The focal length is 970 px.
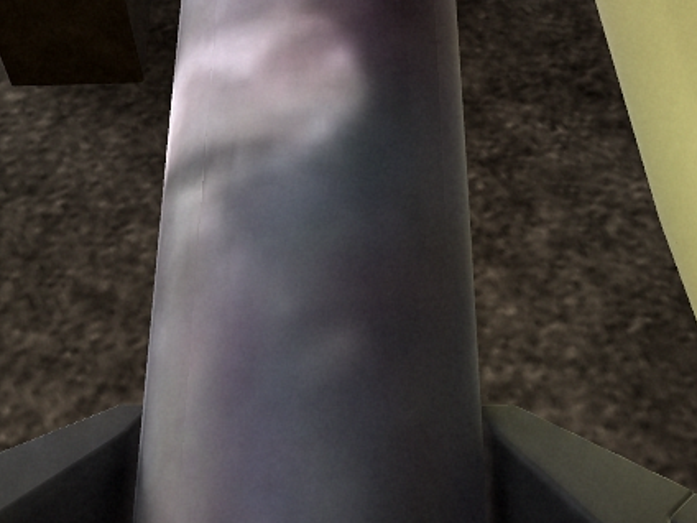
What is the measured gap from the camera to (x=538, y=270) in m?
0.768

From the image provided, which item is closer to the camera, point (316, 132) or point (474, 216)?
point (316, 132)

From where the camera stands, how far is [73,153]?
0.840 metres

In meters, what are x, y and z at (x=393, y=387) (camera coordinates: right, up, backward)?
(0.004, -0.011, -0.087)

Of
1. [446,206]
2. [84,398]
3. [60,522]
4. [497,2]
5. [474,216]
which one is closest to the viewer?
[60,522]

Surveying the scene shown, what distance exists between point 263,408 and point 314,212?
0.81 inches

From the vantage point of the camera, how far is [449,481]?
8.7cm

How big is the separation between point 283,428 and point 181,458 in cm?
1.0

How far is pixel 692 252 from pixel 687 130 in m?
0.041

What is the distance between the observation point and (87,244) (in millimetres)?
788

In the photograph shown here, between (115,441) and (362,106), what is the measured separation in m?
0.042

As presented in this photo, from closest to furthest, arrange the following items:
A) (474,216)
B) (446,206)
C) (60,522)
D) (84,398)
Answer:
(60,522) → (446,206) → (84,398) → (474,216)

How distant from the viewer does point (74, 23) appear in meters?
0.826

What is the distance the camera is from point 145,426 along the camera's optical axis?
94 mm

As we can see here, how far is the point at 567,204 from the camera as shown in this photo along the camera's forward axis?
0.806 metres

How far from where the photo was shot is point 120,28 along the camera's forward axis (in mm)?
833

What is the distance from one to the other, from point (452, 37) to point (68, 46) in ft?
2.584

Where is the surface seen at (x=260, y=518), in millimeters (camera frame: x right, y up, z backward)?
(-7, -21, -80)

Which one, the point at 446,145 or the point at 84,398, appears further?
the point at 84,398

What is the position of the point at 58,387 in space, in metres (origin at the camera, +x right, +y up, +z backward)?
(-0.214, -0.093, -0.717)

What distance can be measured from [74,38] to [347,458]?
2.690ft

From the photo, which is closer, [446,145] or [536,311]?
[446,145]

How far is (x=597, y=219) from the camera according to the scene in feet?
2.610
